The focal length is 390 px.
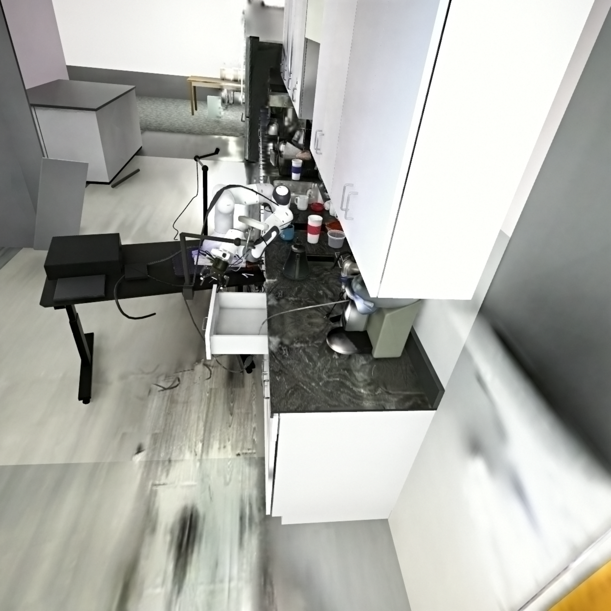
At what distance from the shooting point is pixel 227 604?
163.7cm

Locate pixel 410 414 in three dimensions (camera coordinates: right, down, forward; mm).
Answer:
(395, 410, 1489)

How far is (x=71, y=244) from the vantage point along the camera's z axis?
7.403 feet

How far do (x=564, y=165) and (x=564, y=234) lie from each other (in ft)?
0.51

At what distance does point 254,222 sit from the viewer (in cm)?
179.0

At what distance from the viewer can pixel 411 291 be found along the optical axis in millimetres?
1223

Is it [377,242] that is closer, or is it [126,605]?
[377,242]

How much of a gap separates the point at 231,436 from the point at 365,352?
3.528 ft

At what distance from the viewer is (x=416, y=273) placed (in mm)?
1186

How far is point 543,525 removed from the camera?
3.074ft

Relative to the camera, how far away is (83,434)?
2212 mm

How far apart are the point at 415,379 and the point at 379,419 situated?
0.23 meters

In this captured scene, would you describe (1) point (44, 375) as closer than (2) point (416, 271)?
No

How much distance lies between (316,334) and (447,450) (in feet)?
2.29

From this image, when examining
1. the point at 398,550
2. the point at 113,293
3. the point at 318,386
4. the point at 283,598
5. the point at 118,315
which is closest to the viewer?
the point at 318,386

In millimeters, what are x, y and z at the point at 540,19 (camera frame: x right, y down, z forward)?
(496, -604, 833)

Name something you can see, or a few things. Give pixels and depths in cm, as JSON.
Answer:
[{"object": "black kettle", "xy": [301, 266], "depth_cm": 208.8}, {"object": "cabinet door", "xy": [324, 76], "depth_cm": 210.4}, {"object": "laptop", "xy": [68, 287], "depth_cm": 203.7}]

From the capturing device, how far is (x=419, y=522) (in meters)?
1.61
